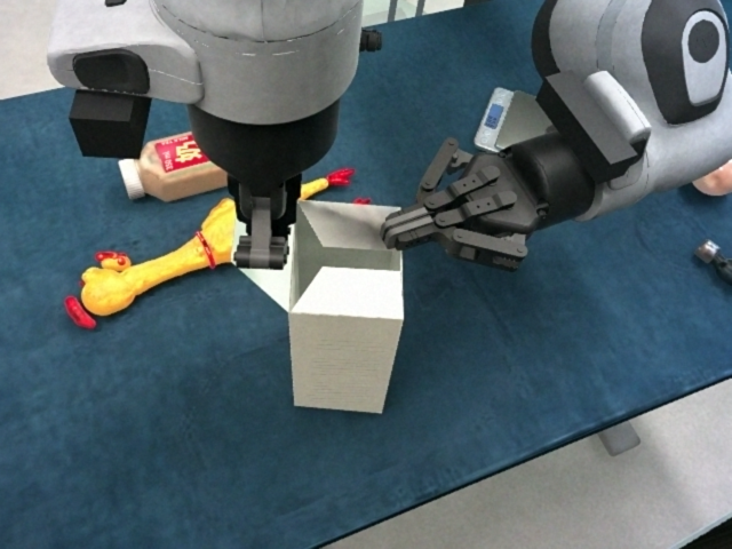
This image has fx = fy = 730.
Find the distance between the surface at (601, 418) and the surface at (652, 297). Straight line: 163 mm.
Find the distance between the yellow rubber chicken seen at (117, 288) and the surface at (558, 24). Straight line: 484 mm.
Find the distance between the surface at (166, 92) and the surface at (6, 392). Straight line: 501 mm.
Find the distance between the surface at (334, 435) and the surface at (211, 84). Straight line: 469 mm.
Let me know the depth of the surface at (6, 392). Approximately 693 mm.
Camera distance of the yellow rubber chicken seen at (117, 288)? Depth: 717 mm.
Looking at this photo, is the surface at (334, 435) or the surface at (211, 84) farther from where the picture was taken? The surface at (334, 435) is further away.
How far does the camera sit from the surface at (558, 24)? It's roughly 654 mm from the lens.
